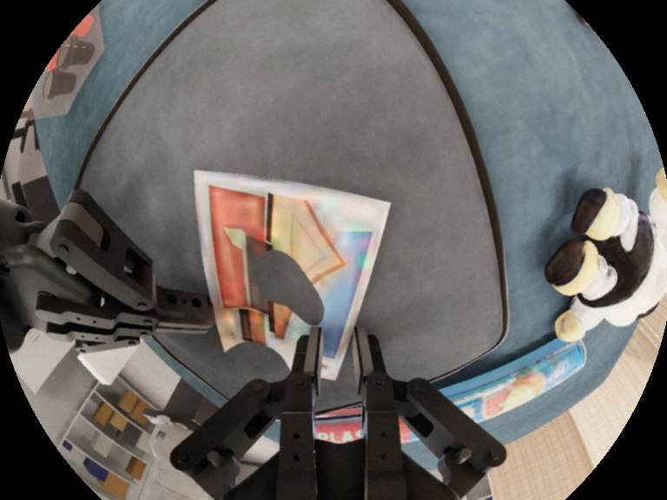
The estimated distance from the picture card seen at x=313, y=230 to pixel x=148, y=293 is 8.4cm.
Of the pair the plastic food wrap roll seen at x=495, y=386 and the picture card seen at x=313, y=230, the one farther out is the plastic food wrap roll.
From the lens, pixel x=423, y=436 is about 7.9cm away.
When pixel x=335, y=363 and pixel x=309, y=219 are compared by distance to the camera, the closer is pixel x=309, y=219.
